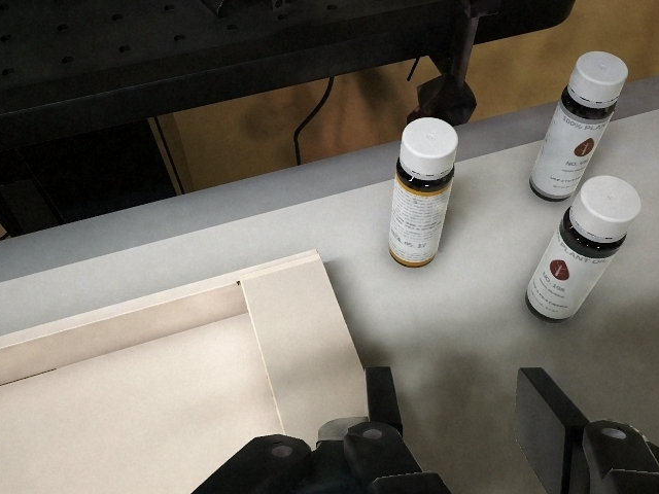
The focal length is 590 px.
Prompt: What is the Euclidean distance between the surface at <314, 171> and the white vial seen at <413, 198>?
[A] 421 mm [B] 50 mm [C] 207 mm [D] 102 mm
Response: [D]

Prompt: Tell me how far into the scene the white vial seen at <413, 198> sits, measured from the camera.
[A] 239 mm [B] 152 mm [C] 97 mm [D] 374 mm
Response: [A]

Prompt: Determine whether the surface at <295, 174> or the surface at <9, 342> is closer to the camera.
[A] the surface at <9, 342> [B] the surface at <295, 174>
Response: [A]

